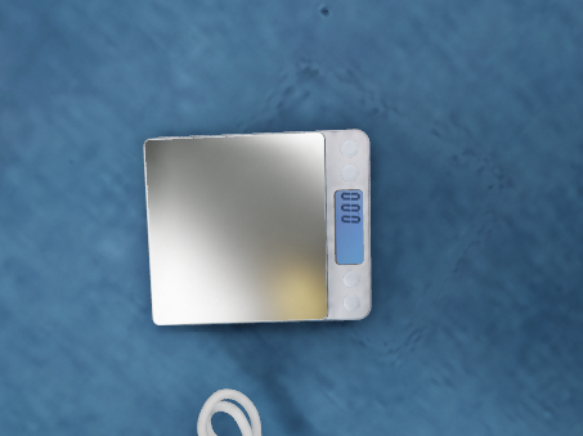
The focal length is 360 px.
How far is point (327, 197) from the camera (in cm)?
19.7
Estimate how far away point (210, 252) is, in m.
0.194
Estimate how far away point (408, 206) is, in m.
0.208
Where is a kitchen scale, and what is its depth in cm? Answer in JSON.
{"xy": [278, 255], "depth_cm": 19.3}
